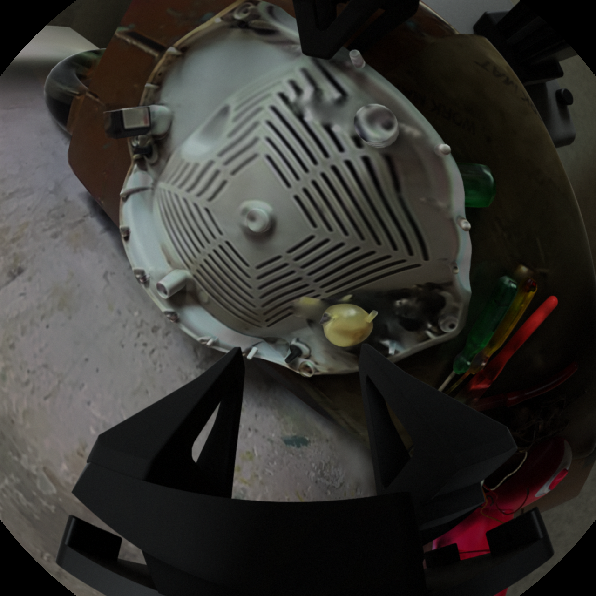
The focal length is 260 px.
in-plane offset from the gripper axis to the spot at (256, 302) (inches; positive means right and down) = [-1.4, 1.0]
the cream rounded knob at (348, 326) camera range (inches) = 7.3
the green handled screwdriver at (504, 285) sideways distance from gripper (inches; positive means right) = 6.4
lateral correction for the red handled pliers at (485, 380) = right
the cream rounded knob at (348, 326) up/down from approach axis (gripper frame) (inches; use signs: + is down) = 1.2
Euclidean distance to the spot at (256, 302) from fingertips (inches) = 3.9
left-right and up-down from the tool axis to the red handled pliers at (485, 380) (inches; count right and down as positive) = [7.7, 3.9]
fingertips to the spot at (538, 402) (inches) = 13.4
